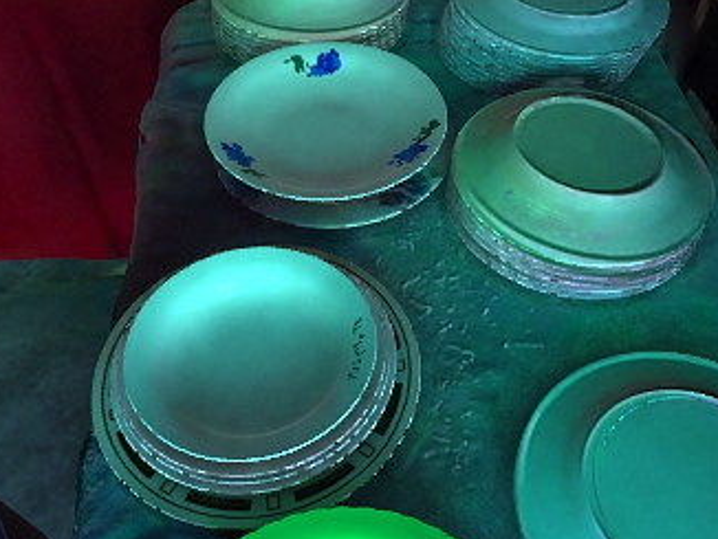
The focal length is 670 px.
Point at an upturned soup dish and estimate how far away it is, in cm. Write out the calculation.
Location: (619, 157)
Edge pixels: (454, 177), (713, 177)
Apparent size = 713 - 454 = 259 px
True size ≈ 24.1 cm
Distance from the camera = focal length · true size / apparent size = 670 · 24.1 / 259 = 62.3 cm
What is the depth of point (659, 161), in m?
0.591
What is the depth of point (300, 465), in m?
0.452
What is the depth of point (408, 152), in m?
0.645
